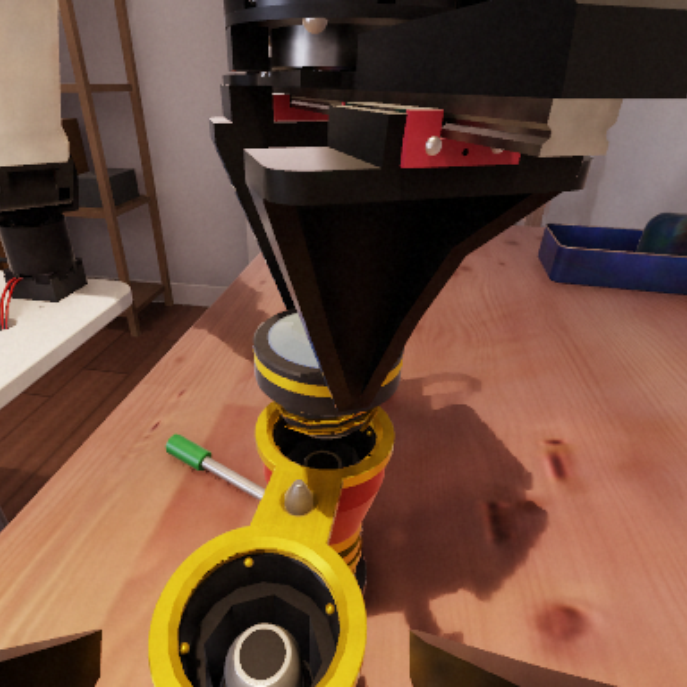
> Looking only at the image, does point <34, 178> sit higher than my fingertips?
Yes.
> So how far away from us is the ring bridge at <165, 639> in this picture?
10.8 cm.
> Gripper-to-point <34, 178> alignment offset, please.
22.7 cm to the left, then 23.9 cm up.
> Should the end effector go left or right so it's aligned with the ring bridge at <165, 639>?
Left.
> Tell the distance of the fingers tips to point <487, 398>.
29.7 cm.
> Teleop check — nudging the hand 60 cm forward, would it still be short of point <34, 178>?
No.
